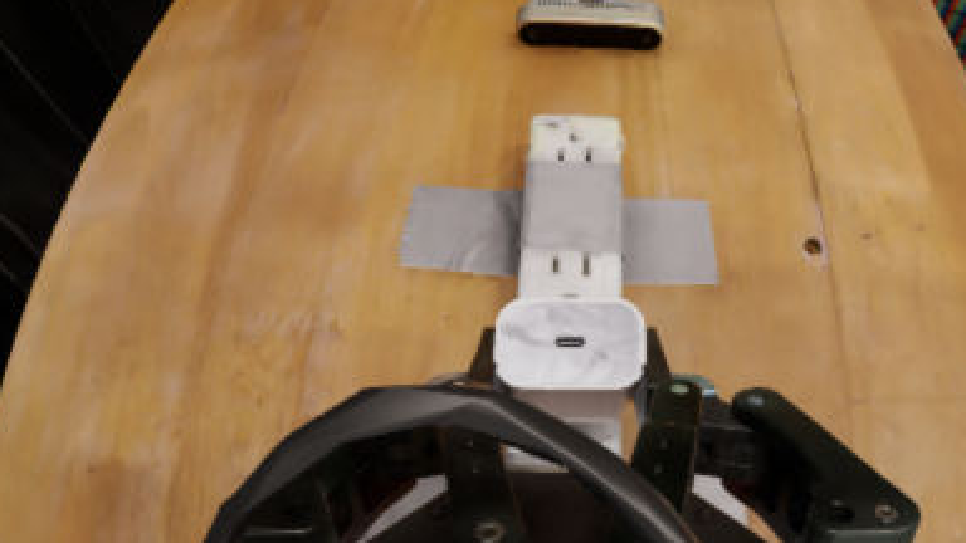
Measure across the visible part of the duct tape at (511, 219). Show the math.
Real size ≈ 14.9 cm
Edge pixels: (407, 209), (711, 228)
Size in the image = √((711 − 407)² + (228 − 209)²) = 305 px
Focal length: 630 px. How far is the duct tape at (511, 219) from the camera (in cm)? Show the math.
Depth = focal length × real size / size in the image = 630 × 14.9 / 305 = 30.8 cm
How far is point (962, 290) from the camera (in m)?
0.287
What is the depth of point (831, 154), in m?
0.323
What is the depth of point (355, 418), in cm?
6.1
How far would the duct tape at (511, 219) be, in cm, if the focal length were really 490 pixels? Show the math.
Depth = focal length × real size / size in the image = 490 × 14.9 / 305 = 23.9 cm
